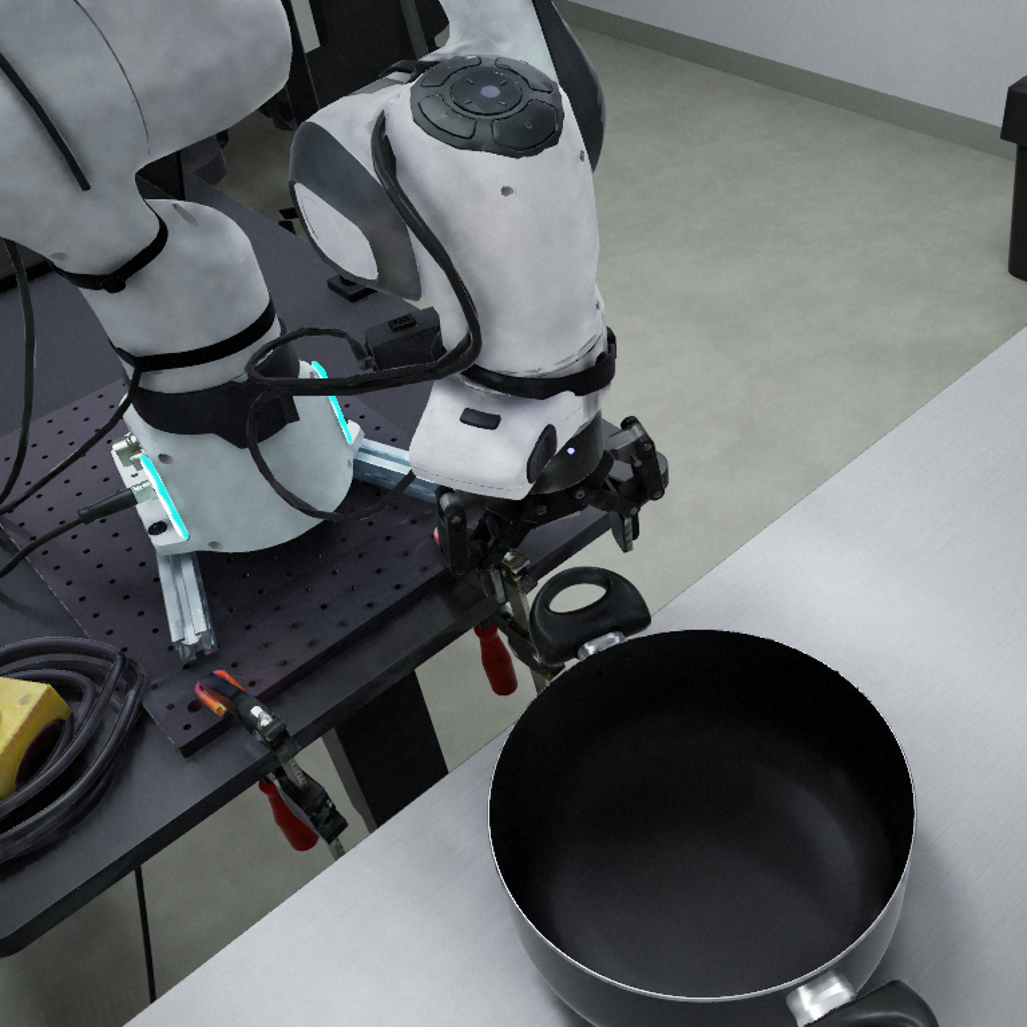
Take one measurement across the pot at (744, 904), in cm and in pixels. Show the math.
True size: about 25.3 cm
Edge pixels: (488, 796), (915, 796)
Size in the image = 915 - 488 = 427 px
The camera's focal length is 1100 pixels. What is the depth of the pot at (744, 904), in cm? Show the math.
Distance from the camera = focal length * true size / size in the image = 1100 * 25.3 / 427 = 65.2 cm
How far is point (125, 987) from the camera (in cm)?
163.3
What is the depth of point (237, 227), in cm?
74.8
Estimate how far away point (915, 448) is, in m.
0.992
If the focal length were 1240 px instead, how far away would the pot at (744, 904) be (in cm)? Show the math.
Distance from the camera = focal length * true size / size in the image = 1240 * 25.3 / 427 = 73.5 cm
